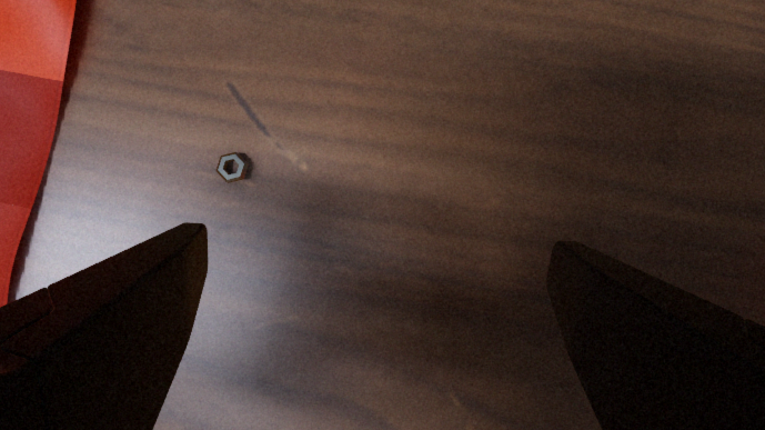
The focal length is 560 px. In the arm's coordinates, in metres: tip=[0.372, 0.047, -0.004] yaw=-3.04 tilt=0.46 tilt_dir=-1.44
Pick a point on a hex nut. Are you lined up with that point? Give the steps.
Hex nut: at (222, 170)
Spot straight below the gripper: (364, 243)
Gap right in the image ≈ -0.045 m
Gap up in the image ≈ 0.021 m
Image right, in the arm's axes = (cos(yaw), sin(yaw)) = (cos(-3.04), sin(-3.04)) = (-0.995, -0.101)
Image up, in the arm's axes = (-sin(yaw), cos(yaw)) = (0.101, -0.995)
Move = gap right × image right + gap up × image up = -0.045 × (-0.995, -0.101) + 0.021 × (0.101, -0.995) = (0.047, -0.016) m
New position = tip + move = (0.372, 0.047) + (0.047, -0.016) = (0.419, 0.031) m
Distance to move = √(0.047² + (-0.016)²) = 0.050 m
Lined up (within 0.02 m)? 0.050 ≥ 0.02, so no
